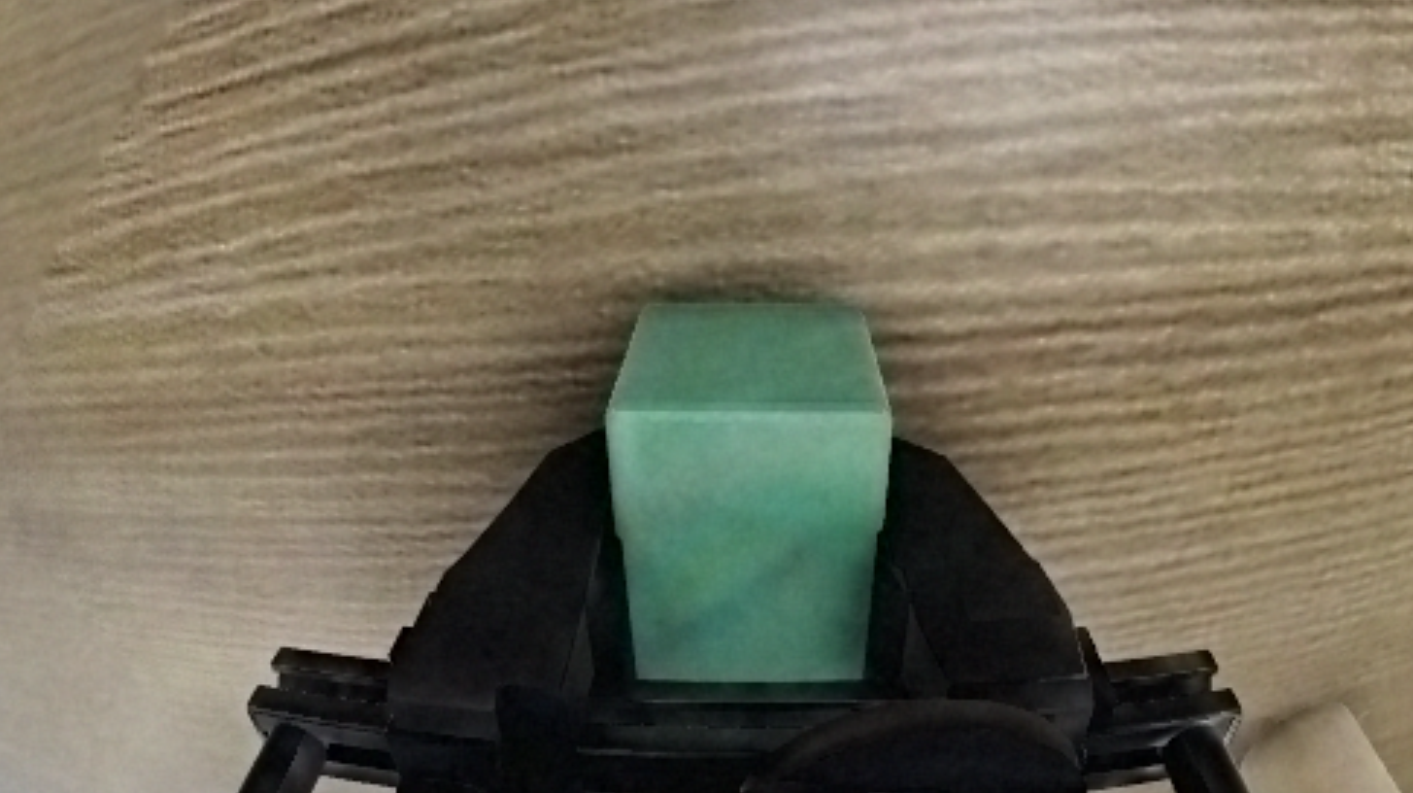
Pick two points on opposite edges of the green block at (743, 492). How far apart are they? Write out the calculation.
Physical size ≈ 2.8 cm
Opposite edges: (612, 492), (885, 492)
Apparent size = 885 - 612 = 273 px
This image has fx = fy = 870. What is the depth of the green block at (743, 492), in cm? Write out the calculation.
Distance from the camera = focal length × physical size / apparent size = 870 × 2.8 / 273 = 8.9 cm
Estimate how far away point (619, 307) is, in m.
0.114
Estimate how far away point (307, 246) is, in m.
0.111
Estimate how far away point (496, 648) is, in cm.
7.1
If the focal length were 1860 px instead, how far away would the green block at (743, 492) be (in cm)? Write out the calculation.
Distance from the camera = focal length × physical size / apparent size = 1860 × 2.8 / 273 = 19.1 cm
